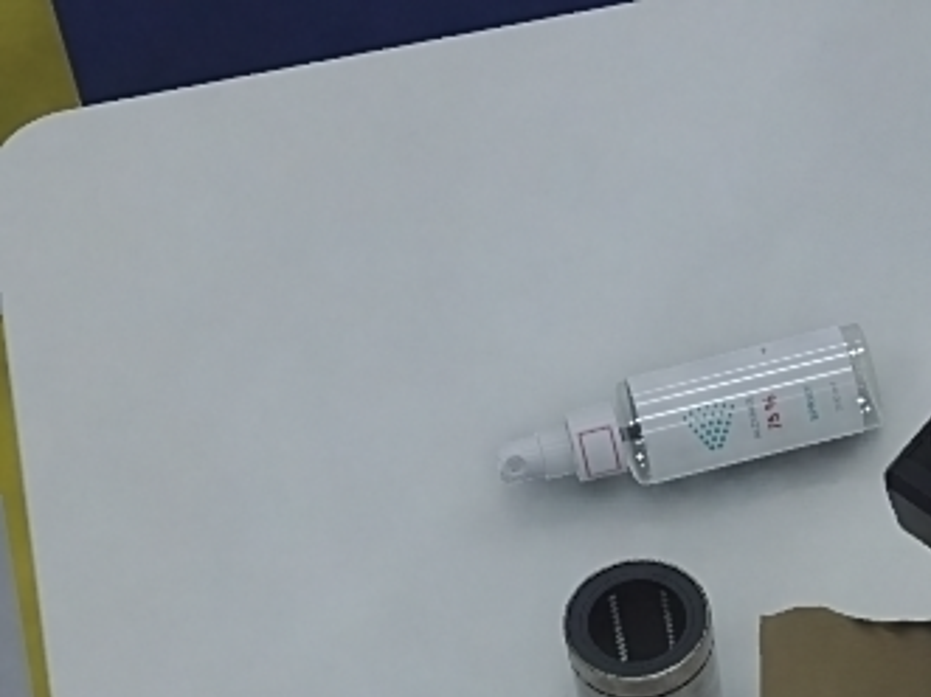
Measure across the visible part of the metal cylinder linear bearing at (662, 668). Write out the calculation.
Physical size: about 5.1 cm
Endpoints: (574, 687), (716, 657)
Size in pixels = sqrt((716 - 574)^2 + (687 - 657)^2) = 145 px
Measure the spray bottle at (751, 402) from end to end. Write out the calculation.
Physical size: about 9.5 cm
Endpoints: (621, 435), (874, 372)
Size in pixels = sqrt((874 - 621)^2 + (435 - 372)^2) = 261 px
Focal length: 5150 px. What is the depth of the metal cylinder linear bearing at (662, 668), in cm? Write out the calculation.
Distance from the camera = focal length * physical size / size in pixels = 5150 * 5.1 / 145 = 181.1 cm
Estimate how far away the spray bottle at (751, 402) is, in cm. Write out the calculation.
Distance from the camera = focal length * physical size / size in pixels = 5150 * 9.5 / 261 = 187.5 cm
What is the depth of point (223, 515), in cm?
191.2
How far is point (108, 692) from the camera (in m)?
1.872
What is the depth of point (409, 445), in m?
1.925
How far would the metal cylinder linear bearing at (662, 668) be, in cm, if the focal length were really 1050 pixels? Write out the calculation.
Distance from the camera = focal length * physical size / size in pixels = 1050 * 5.1 / 145 = 36.9 cm
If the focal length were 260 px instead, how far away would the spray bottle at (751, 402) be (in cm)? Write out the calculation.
Distance from the camera = focal length * physical size / size in pixels = 260 * 9.5 / 261 = 9.5 cm
